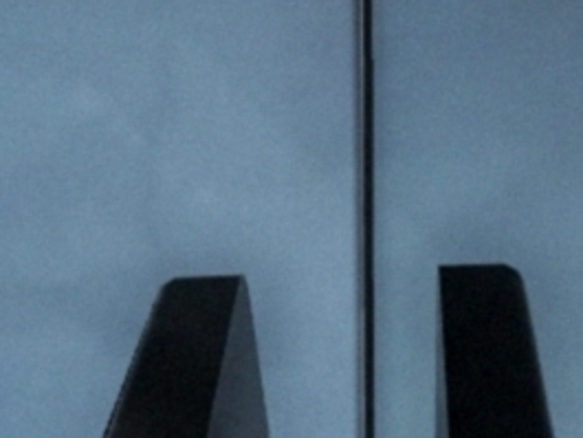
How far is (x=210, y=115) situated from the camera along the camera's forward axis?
0.117m

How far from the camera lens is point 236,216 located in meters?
0.119

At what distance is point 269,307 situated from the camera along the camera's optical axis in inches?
4.79

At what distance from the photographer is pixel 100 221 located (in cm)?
12.1

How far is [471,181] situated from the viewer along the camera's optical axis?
11.7cm

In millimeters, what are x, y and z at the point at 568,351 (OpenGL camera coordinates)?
(28, -13, -122)

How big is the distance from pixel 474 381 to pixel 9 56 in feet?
0.197

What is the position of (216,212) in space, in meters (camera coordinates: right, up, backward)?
(-0.007, 0.001, -0.119)

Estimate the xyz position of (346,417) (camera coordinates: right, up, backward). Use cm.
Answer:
(0.6, -2.0, -12.5)

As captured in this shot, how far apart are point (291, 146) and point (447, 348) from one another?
41 mm

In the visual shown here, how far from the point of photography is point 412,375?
0.124m

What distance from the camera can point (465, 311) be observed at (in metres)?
0.084

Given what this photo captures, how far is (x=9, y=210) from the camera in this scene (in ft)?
0.397

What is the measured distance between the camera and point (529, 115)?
115mm
